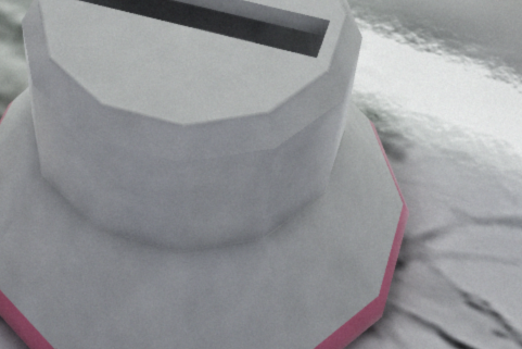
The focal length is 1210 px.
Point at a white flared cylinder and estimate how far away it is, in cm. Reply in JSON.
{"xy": [246, 240], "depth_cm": 16.4}
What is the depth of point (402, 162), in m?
0.200
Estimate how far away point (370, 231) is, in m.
0.178
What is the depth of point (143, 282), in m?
0.166
